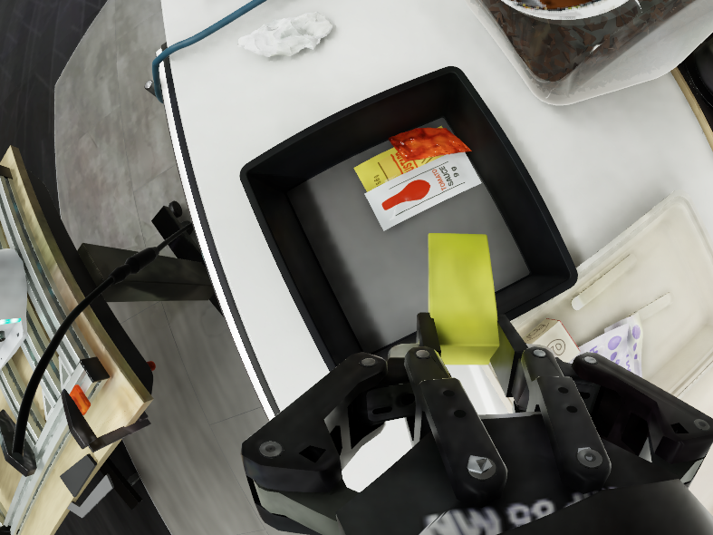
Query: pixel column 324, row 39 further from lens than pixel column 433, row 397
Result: Yes
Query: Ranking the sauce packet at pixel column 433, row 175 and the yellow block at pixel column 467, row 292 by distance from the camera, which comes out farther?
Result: The sauce packet
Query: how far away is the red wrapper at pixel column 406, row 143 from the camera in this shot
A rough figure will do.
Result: Around 28 cm
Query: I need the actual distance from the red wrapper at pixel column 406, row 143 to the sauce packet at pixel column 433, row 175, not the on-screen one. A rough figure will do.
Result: Around 3 cm
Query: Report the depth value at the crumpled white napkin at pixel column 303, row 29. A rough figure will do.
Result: Around 30 cm
